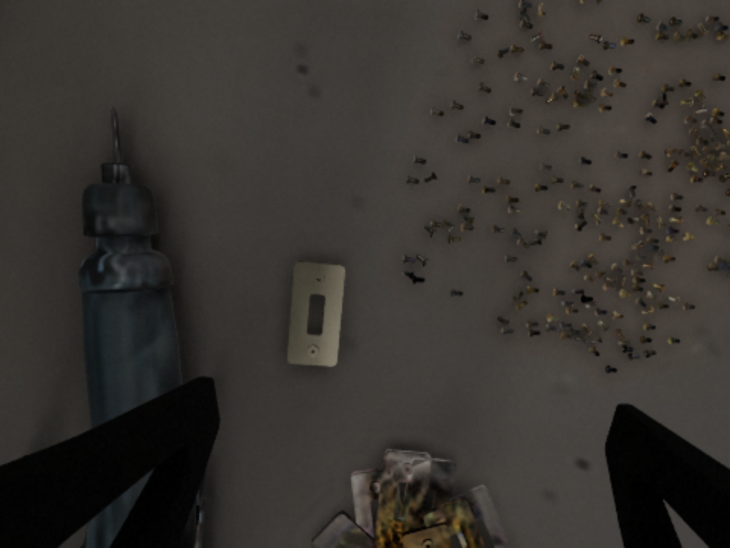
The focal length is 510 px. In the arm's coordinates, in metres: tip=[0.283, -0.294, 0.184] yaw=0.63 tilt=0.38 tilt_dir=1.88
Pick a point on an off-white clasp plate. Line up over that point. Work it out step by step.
Off-white clasp plate: pixel (303, 347)
Spot straight below the gripper: (387, 306)
Offset right in the picture ≈ -0.037 m
Offset up in the picture ≈ -0.020 m
Picture right, in the arm's axes = (cos(yaw), sin(yaw)) = (cos(0.63), sin(0.63)) = (0.808, 0.589)
Picture up, in the arm's axes = (-sin(yaw), cos(yaw)) = (-0.589, 0.808)
Move = offset right * picture right + offset up * picture up = -0.037 * (0.808, 0.589) + (-0.020) * (-0.589, 0.808) = (-0.018, -0.038) m
New position = tip + move = (0.283, -0.294) + (-0.018, -0.038) = (0.265, -0.332) m
Length of the move = sqrt((-0.018)^2 + (-0.038)^2) = 0.042 m
Lined up already (within 0.02 m)? 0.042 >= 0.02, so no
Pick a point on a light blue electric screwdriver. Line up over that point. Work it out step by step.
Light blue electric screwdriver: pixel (123, 265)
Spot straight below the gripper: (387, 306)
Offset right in the picture ≈ -0.101 m
Offset up in the picture ≈ 0.017 m
Picture right, in the arm's axes = (cos(yaw), sin(yaw)) = (cos(0.63), sin(0.63)) = (0.808, 0.589)
Picture up, in the arm's axes = (-sin(yaw), cos(yaw)) = (-0.589, 0.808)
Move = offset right * picture right + offset up * picture up = -0.101 * (0.808, 0.589) + 0.017 * (-0.589, 0.808) = (-0.092, -0.046) m
New position = tip + move = (0.283, -0.294) + (-0.092, -0.046) = (0.191, -0.340) m
Length of the move = sqrt((-0.092)^2 + (-0.046)^2) = 0.103 m
Lined up already (within 0.02 m)? 0.103 >= 0.02, so no
